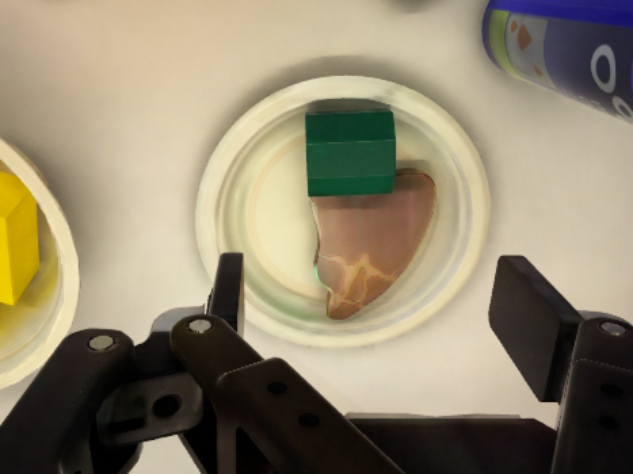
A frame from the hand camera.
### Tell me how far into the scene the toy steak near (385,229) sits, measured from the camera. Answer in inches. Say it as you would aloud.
twelve inches

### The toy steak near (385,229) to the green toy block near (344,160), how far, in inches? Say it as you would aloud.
two inches

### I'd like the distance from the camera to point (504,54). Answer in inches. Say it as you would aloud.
ten inches

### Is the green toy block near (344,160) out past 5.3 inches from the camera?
yes

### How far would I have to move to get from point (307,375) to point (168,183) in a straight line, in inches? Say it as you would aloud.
six inches

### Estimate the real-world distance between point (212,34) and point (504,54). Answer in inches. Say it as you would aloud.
five inches

